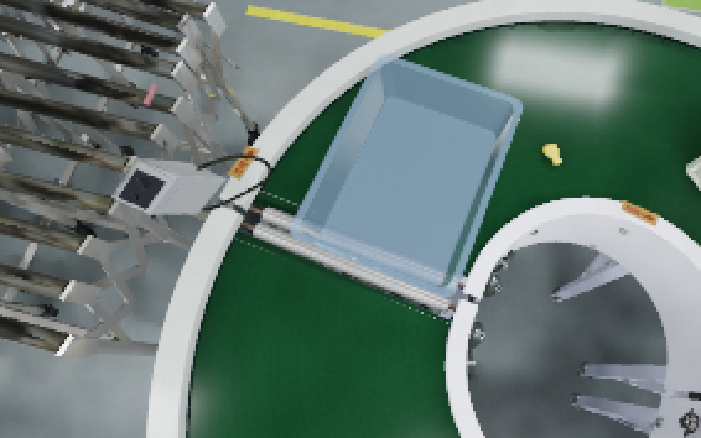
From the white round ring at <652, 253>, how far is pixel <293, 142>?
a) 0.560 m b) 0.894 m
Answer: b
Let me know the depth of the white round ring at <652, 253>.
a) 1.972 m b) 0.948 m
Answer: b
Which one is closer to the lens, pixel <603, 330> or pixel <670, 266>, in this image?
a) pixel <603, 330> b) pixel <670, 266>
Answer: b
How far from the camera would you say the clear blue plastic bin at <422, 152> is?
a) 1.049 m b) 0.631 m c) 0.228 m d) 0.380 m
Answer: a
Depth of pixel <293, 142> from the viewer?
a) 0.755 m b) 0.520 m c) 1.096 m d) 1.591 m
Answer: c
